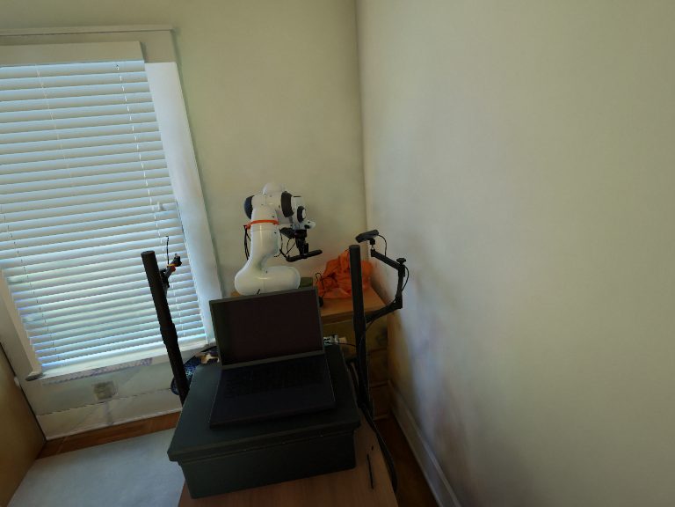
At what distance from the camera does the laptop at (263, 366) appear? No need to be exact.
The distance from the camera to the laptop at (263, 366) is 4 feet.

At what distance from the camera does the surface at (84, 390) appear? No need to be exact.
The distance from the camera to the surface at (84, 390) is 7 feet.

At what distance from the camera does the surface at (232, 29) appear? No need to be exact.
The distance from the camera to the surface at (232, 29) is 6 feet.

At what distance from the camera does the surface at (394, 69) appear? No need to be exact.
The distance from the camera to the surface at (394, 69) is 5 feet.

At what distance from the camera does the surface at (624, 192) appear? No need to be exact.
The distance from the camera to the surface at (624, 192) is 2 feet.

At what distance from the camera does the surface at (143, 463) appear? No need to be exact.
The distance from the camera to the surface at (143, 463) is 7 feet.

